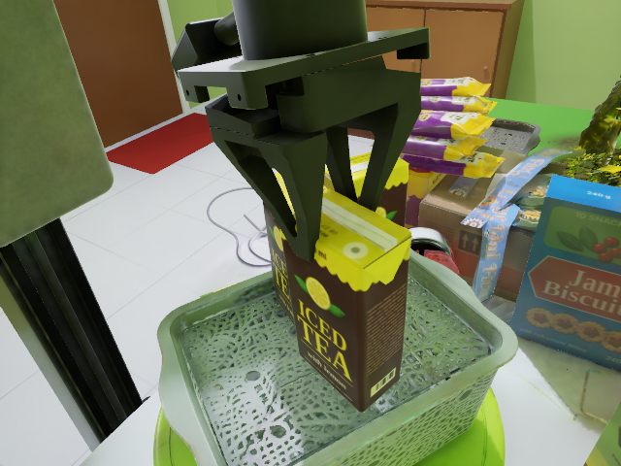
A string stretched from the perforated plastic container at x=431, y=282 to the tea carton at x=357, y=332 would measure 0.193 m.
When the blue banner strip at x=499, y=218 and the spot at x=338, y=235 are compared by distance to the camera, the closer is the spot at x=338, y=235.
The tea carton at x=357, y=332 has a depth from the camera of 0.231 m.
distance from the wrapped cake at x=467, y=145 to the blue banner strip at x=499, y=218 is roughly 0.115 m
From the camera's viewpoint, the farther of the wrapped cake at x=467, y=145 and the perforated plastic container at x=431, y=282 is the wrapped cake.
In this image, the depth of the spot at x=605, y=430 is roughly 0.341 m.
